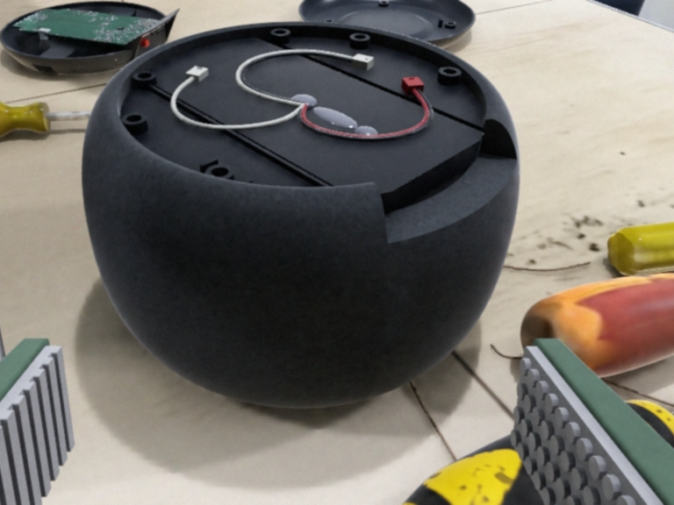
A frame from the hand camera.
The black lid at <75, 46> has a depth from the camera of 461 mm.
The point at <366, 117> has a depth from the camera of 215 mm.
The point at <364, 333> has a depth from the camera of 186 mm.
